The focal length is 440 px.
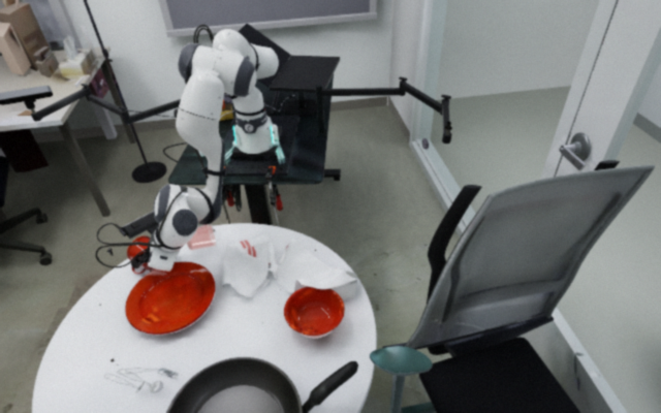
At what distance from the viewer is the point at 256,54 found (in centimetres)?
144.7

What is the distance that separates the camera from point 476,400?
1.22 meters

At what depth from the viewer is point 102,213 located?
9.019 ft

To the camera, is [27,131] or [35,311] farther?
[27,131]

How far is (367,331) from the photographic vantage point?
120.6cm

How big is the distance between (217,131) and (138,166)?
2.23m

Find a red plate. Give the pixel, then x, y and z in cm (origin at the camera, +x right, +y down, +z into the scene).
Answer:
[162,310], at (-48.7, 30.1, 126.9)

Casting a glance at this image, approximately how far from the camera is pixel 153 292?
4.332ft

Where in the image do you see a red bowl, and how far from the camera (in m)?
(308, 303), 1.268 m

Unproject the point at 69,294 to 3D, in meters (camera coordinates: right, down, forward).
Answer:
(-1.369, 0.463, 2.294)

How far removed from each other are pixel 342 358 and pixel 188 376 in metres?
0.40

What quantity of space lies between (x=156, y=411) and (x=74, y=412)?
0.20 meters

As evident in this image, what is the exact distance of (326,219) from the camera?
8.766 ft

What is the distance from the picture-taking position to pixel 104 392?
109.9 centimetres

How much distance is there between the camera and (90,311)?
129.5 centimetres

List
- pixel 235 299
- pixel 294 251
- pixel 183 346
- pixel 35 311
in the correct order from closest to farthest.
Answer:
pixel 183 346 → pixel 235 299 → pixel 294 251 → pixel 35 311

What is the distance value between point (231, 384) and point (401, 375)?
42.5 centimetres

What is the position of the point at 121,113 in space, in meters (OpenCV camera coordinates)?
(-0.824, -0.368, 1.722)
